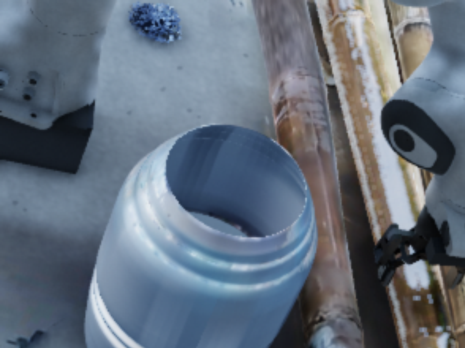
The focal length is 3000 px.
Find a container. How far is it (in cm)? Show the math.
Location: (181, 247)
Edges: (107, 223), (289, 314)
Size in pixels = √((289 - 107)² + (314 - 223)²) = 203 px
Real size ≈ 24.4 cm
Distance = focal length · real size / size in pixels = 3000 · 24.4 / 203 = 360.6 cm
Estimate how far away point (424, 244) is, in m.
3.83
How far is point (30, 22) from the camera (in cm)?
378.5
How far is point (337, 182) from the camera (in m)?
4.01
